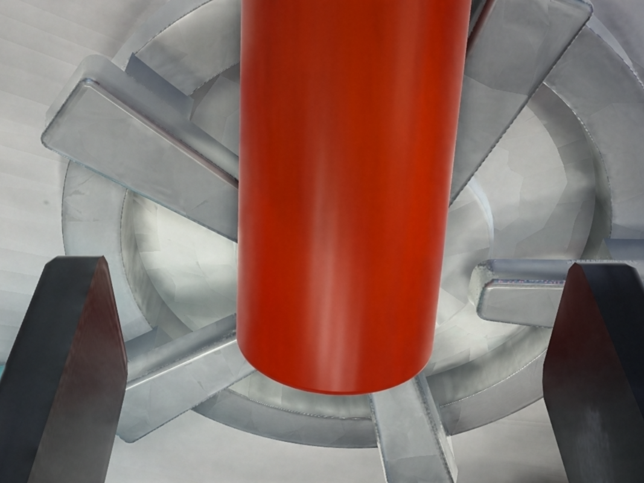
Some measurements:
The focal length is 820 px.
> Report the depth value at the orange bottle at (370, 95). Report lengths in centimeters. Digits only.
11.3
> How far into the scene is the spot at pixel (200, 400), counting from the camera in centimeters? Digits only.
18.5
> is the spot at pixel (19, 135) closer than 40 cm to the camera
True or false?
True.
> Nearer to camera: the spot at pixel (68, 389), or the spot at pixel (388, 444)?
spot at pixel (68, 389)
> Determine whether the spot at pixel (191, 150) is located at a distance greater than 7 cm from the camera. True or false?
True.
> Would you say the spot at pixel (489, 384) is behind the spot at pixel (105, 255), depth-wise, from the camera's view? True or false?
True.
